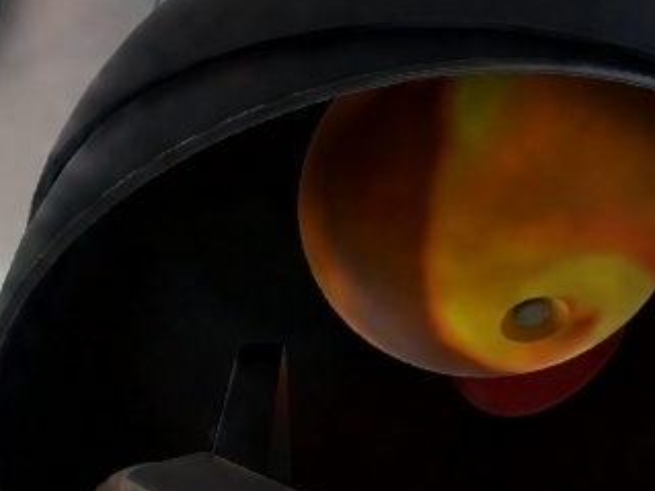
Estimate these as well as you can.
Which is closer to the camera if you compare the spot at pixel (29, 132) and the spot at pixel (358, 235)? the spot at pixel (358, 235)
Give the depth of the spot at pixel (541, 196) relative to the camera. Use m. about 0.194m
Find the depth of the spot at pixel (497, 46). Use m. about 0.168m
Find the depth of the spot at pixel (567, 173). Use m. about 0.194m
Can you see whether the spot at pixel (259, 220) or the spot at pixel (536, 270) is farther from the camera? the spot at pixel (259, 220)
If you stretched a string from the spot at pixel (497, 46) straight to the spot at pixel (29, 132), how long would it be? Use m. about 0.168m
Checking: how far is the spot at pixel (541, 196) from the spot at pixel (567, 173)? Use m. about 0.006m
